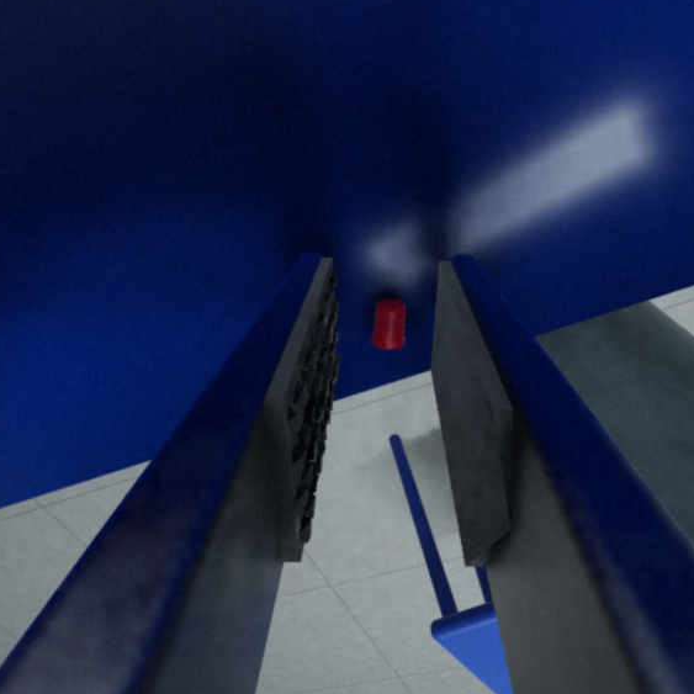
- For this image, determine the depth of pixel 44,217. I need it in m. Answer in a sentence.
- Looking through the camera, pixel 44,217 is about 0.107 m away.
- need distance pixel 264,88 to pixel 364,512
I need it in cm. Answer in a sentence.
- The direct distance between pixel 264,88 and pixel 364,512 works out to 121.0 cm.
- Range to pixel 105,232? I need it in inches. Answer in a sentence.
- From the viewpoint of this photo, pixel 105,232 is 4.2 in away.
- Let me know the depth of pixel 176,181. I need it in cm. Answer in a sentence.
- Pixel 176,181 lies at roughly 10.1 cm from the camera.
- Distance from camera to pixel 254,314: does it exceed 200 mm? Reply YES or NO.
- NO.
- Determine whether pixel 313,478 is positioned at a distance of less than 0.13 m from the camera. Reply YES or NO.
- YES.
